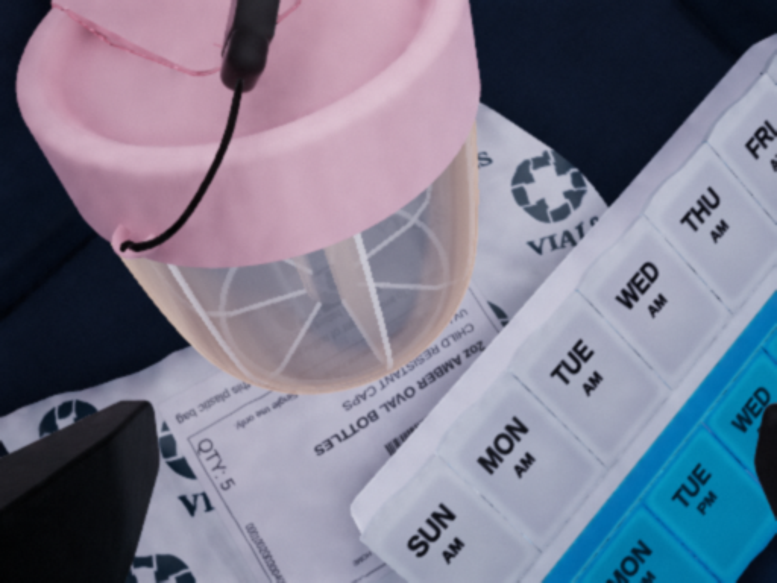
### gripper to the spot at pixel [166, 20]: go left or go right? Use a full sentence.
To line up with the spot at pixel [166, 20], the gripper must shift left.

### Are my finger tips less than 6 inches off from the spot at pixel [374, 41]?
Yes.

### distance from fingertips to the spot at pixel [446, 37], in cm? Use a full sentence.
Measured from the fingertips, the spot at pixel [446, 37] is 7.1 centimetres away.

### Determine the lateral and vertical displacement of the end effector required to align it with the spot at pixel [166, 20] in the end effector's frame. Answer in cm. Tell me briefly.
The gripper should go 5.5 centimetres left and 5.2 centimetres up.

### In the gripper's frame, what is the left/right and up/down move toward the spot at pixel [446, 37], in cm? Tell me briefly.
Move the gripper 0.1 centimetres right and 5.0 centimetres up.

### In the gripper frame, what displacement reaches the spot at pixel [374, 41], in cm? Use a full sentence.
Move the gripper 1.2 centimetres left, 4.9 centimetres up and 6.0 centimetres forward.

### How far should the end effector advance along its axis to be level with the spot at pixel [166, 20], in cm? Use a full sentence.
Ignoring sideways offset, the spot at pixel [166, 20] is ahead of the fingertips along the gripper's pointing direction by 7.6 centimetres.

